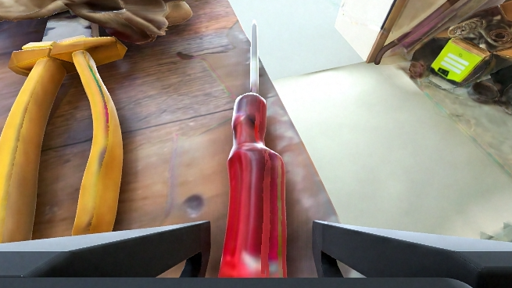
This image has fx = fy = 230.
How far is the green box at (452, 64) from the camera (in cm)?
116.3
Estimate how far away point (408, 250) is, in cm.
3.8
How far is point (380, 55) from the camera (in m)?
1.332
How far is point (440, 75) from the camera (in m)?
1.264
